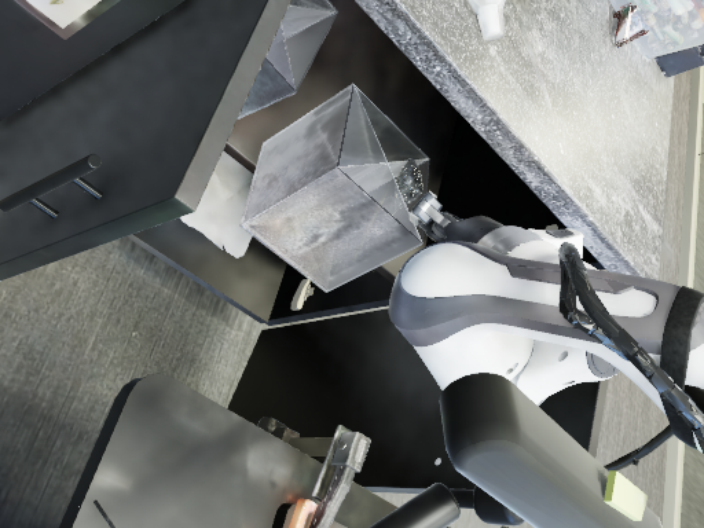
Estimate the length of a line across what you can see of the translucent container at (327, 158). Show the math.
Physical size: about 21.7 cm
Opposite edges: (279, 256), (403, 133)
Size in pixels = sqrt((403 - 279)^2 + (256 - 133)^2) = 175 px
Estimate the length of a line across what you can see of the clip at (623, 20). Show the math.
Physical size: about 4.4 cm
Opposite edges: (618, 10), (633, 40)
Size in pixels = sqrt((633 - 618)^2 + (40 - 10)^2) = 34 px
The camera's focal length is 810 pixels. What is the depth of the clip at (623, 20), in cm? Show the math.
Depth = focal length * physical size / size in pixels = 810 * 4.4 / 34 = 104.8 cm
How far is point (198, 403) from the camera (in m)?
0.587
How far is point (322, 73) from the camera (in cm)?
119.6
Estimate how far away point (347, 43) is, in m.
1.249
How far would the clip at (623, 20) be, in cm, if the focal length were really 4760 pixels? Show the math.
Depth = focal length * physical size / size in pixels = 4760 * 4.4 / 34 = 616.0 cm
